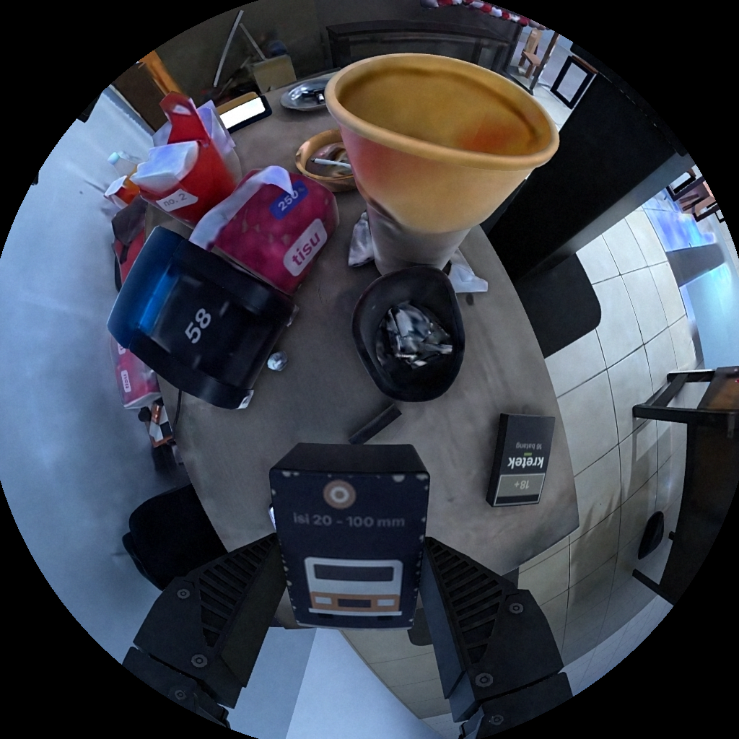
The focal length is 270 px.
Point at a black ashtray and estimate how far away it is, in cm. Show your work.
Position in the image: (426, 289)
Edges: (391, 272), (428, 401)
Size in the image = √((428 − 391)² + (401 − 272)²) = 134 px
Real size ≈ 9.5 cm
Depth = focal length × real size ÷ size in the image = 270 × 9.5 ÷ 134 = 19.1 cm
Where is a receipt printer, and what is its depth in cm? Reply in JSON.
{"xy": [208, 346], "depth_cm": 18.0}
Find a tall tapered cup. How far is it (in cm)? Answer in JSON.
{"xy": [431, 188], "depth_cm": 8.1}
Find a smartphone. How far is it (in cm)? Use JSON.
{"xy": [259, 108], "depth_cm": 24.7}
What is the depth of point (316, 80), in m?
0.240
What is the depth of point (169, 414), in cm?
23.5
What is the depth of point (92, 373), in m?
0.356
